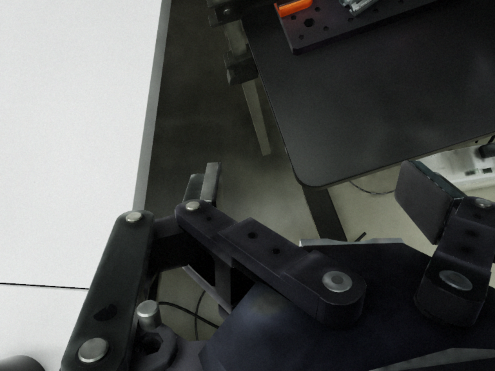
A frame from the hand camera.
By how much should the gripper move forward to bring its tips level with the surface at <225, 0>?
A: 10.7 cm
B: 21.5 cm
B
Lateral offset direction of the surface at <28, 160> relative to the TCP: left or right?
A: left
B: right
A
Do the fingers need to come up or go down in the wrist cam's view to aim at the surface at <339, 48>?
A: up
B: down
A
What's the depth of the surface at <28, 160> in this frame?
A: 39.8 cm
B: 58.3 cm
A
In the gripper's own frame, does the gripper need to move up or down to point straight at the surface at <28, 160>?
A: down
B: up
A
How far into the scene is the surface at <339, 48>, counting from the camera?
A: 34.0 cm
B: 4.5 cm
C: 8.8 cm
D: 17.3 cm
A
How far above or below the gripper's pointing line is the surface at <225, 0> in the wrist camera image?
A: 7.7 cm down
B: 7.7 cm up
B
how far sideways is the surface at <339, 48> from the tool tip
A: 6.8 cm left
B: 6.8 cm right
B
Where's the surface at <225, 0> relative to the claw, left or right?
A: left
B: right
A
